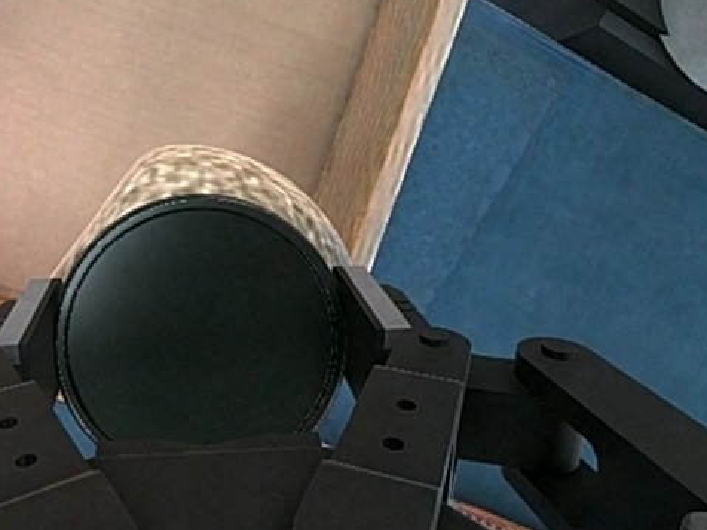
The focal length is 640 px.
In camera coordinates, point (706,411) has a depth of 451 millimetres.
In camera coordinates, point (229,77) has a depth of 354 millimetres.
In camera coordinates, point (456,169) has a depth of 396 millimetres.
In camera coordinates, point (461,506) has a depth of 407 millimetres.
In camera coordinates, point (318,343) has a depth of 145 millimetres.
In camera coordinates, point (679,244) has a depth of 435 millimetres.
